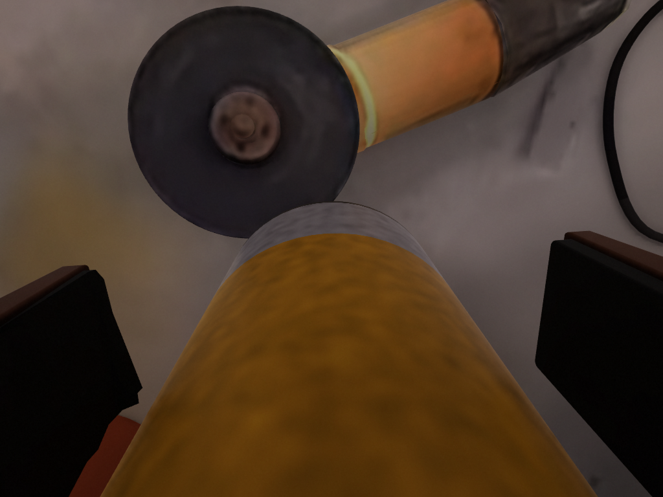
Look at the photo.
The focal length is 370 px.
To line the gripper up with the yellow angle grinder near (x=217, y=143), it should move 48 mm left and 25 mm up.
